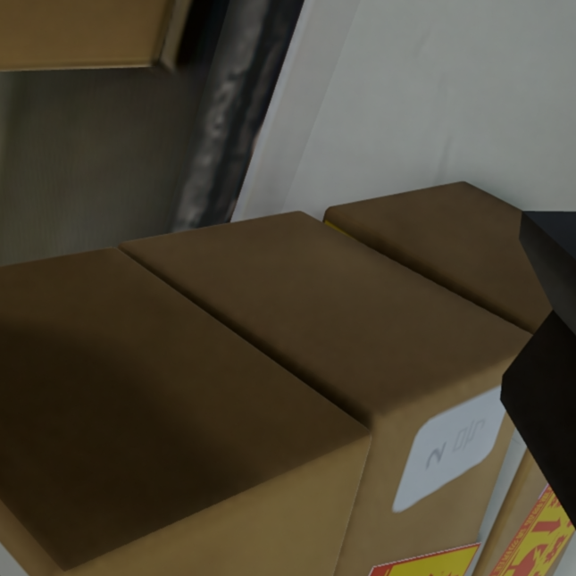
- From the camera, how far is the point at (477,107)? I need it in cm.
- 28.2 centimeters
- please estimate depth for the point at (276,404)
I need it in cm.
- 16.0 centimeters
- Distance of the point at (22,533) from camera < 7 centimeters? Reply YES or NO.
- NO
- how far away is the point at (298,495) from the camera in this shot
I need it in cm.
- 15.0 centimeters
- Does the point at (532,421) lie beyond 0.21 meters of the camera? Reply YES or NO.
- NO
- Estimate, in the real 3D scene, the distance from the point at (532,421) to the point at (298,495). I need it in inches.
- 2.6 inches
